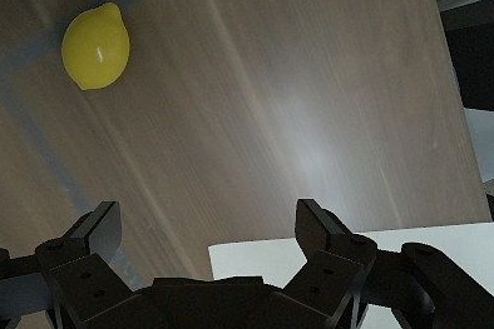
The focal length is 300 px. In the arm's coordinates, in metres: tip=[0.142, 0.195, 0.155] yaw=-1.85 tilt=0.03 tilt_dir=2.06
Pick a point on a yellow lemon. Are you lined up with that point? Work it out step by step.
Yellow lemon: pixel (102, 40)
Where the gripper would land: (212, 133)
Gap right in the image ≈ -0.102 m
Gap up in the image ≈ 0.100 m
Image right, in the arm's axes = (cos(yaw), sin(yaw)) = (cos(-1.85), sin(-1.85)) = (-0.276, -0.961)
Image up, in the arm's axes = (-sin(yaw), cos(yaw)) = (0.961, -0.276)
Move = gap right · image right + gap up · image up = -0.102 · (-0.276, -0.961) + 0.100 · (0.961, -0.276) = (0.124, 0.070) m
New position = tip + move = (0.142, 0.195) + (0.124, 0.070) = (0.266, 0.265) m
Distance to move = √(0.124² + 0.070²) = 0.142 m
Lined up (within 0.02 m)? 0.142 ≥ 0.02, so no
